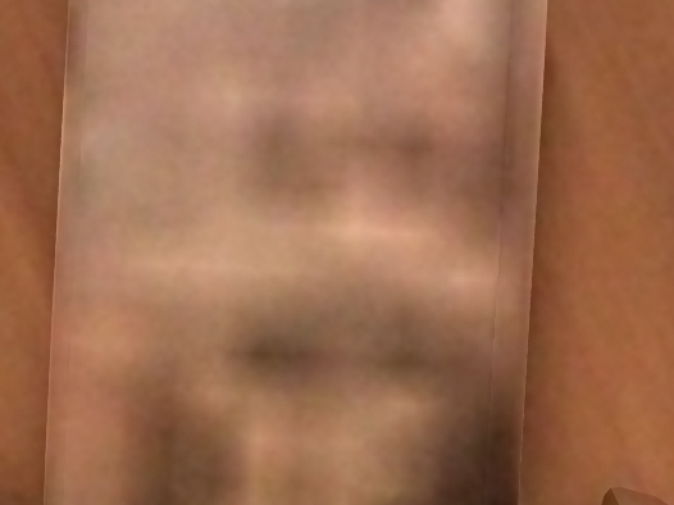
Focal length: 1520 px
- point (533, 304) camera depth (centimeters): 24.3
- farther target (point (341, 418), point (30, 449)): point (30, 449)
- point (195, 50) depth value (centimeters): 18.1
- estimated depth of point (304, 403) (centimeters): 18.2
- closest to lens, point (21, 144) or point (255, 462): point (255, 462)
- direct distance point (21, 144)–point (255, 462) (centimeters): 8.8
